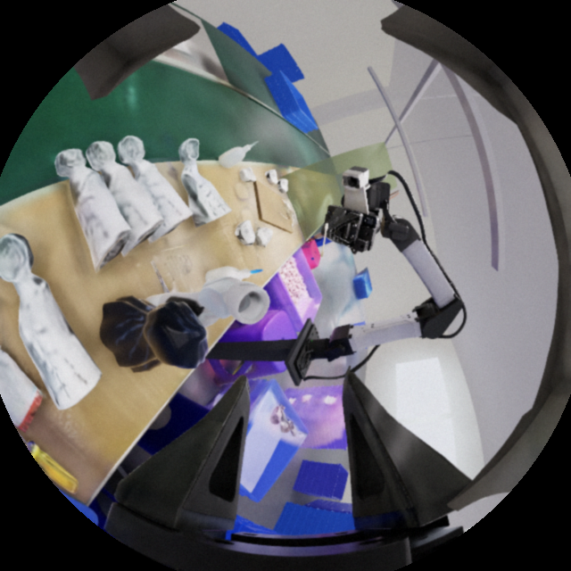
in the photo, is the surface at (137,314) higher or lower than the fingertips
higher

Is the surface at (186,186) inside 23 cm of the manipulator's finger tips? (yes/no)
no

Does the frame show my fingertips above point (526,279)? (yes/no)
no

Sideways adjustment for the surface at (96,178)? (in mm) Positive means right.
-237

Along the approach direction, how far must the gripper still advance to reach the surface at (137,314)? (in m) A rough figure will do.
0.07

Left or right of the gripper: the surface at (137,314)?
left

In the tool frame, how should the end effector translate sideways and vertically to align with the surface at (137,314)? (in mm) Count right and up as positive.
-159, -21

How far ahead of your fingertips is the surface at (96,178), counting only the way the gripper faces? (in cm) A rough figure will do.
12

